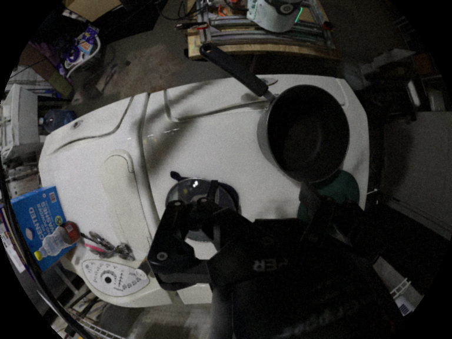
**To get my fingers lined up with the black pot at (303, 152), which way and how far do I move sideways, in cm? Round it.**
15 cm right

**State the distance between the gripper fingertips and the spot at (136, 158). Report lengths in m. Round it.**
~0.35 m

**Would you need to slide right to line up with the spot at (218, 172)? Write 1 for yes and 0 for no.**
0

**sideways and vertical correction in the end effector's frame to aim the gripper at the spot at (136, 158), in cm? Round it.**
28 cm left, 3 cm down

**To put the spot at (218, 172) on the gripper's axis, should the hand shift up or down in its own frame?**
Down

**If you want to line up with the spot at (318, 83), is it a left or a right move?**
Right

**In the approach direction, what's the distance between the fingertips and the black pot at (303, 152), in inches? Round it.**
~9 in

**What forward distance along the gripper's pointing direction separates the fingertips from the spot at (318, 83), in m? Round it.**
~0.32 m

